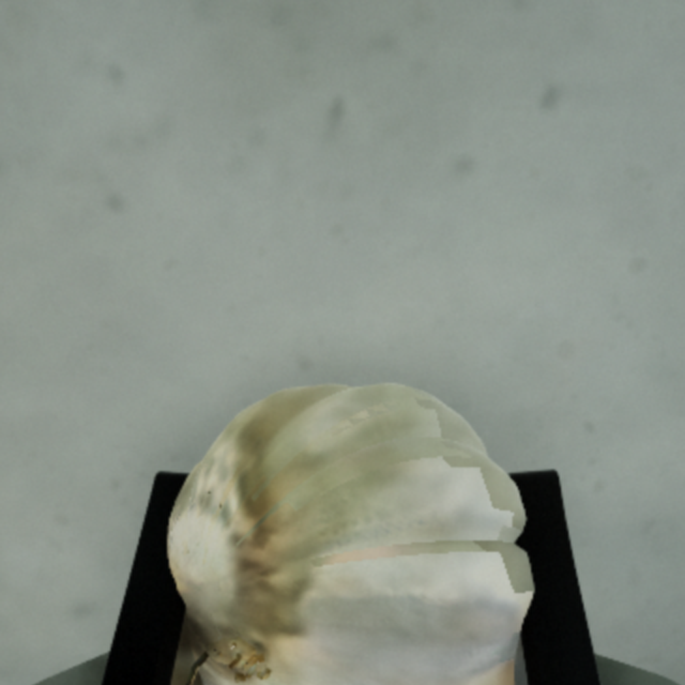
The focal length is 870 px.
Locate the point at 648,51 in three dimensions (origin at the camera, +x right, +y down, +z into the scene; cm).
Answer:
(4.7, -4.5, 13.3)

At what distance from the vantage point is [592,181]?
13.8 cm

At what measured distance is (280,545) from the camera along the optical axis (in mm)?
85

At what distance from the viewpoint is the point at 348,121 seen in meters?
0.132

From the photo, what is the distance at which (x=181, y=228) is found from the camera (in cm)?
13.5

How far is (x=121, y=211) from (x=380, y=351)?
46 mm

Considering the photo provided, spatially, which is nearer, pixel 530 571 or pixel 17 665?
pixel 530 571

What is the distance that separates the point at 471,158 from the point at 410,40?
0.78 inches

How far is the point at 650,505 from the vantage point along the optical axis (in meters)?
0.156

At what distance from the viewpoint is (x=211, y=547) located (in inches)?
3.51

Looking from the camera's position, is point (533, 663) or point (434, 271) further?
point (434, 271)

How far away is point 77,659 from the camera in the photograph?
0.154 metres

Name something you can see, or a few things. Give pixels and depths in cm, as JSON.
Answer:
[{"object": "small garlic bulb", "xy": [423, 595], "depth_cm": 8.2}]

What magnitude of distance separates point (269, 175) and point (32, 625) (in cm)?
8.8

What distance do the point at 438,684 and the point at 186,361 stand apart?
0.073m

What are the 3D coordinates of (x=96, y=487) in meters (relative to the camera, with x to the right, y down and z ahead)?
(-0.041, 0.024, 0.145)

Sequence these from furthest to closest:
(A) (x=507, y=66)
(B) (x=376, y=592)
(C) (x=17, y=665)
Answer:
(C) (x=17, y=665) → (A) (x=507, y=66) → (B) (x=376, y=592)

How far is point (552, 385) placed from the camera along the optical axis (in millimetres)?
148
